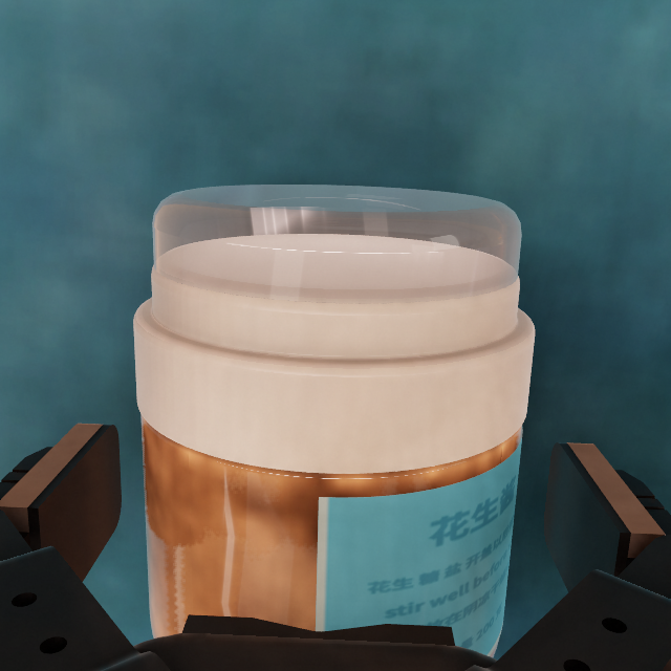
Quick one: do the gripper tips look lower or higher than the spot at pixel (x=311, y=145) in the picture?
The gripper tips are lower in the picture.
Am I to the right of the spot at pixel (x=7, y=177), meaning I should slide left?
Yes
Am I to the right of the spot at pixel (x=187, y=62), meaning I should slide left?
Yes
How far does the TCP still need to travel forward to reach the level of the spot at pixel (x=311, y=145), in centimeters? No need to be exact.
About 3 centimeters along the axis.
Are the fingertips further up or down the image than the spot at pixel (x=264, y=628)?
The fingertips are further up in the image.
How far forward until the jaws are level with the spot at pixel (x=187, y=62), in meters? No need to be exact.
I'd say 0.03 meters.
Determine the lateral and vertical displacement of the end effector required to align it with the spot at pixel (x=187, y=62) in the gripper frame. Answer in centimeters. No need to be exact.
You'd move 3 centimeters to the left and 8 centimeters up.
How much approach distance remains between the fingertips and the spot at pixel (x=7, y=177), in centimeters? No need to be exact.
About 3 centimeters.
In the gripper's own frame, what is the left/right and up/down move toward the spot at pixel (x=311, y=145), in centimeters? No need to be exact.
In the end effector's frame, pointing the fingers straight at the spot at pixel (x=311, y=145) calls for a shift of 1 centimeter to the left and 6 centimeters up.
